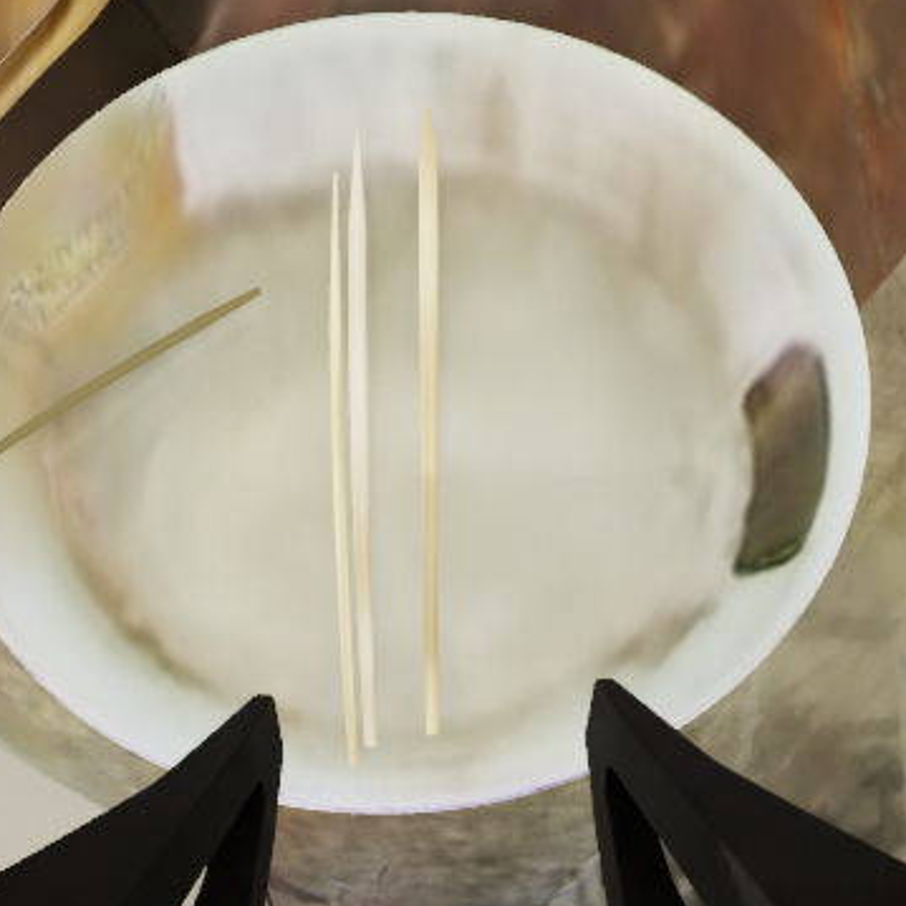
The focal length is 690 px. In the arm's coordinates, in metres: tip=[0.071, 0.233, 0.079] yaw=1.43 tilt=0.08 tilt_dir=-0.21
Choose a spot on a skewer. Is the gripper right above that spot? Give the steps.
Skewer: at (427, 405)
Where the gripper would land: (434, 456)
Offset right in the image ≈ -0.002 m
Offset up in the image ≈ 0.016 m
Image right, in the arm's axes = (cos(yaw), sin(yaw)) = (cos(1.43), sin(1.43)) = (0.140, 0.990)
Image up, in the arm's axes = (-sin(yaw), cos(yaw)) = (-0.990, 0.140)
Move = offset right · image right + offset up · image up = -0.002 · (0.140, 0.990) + 0.016 · (-0.990, 0.140) = (-0.016, 0.000) m
Goal = tip + move = (0.071, 0.233) + (-0.016, 0.000) = (0.055, 0.233) m
Length of the move = √((-0.016)² + 0.000²) = 0.016 m
Lined up (within 0.02 m)? 0.016 < 0.02, so yes
